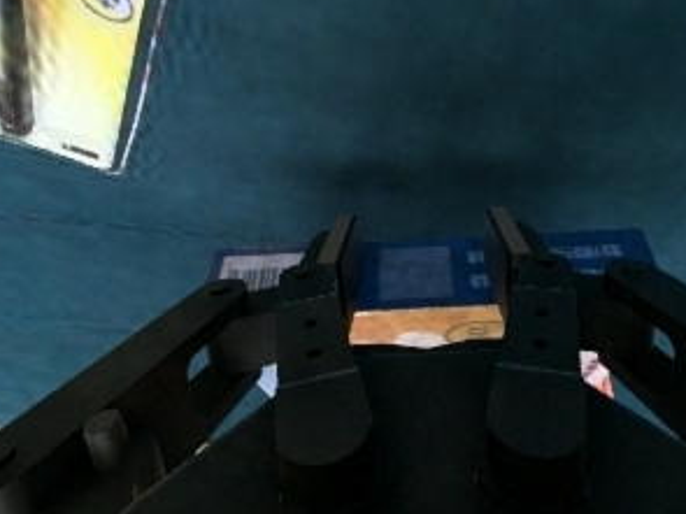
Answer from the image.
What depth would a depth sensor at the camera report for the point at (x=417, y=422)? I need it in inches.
3

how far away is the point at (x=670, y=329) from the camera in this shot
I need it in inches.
3

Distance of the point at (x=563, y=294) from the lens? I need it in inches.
3

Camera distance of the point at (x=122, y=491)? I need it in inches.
3

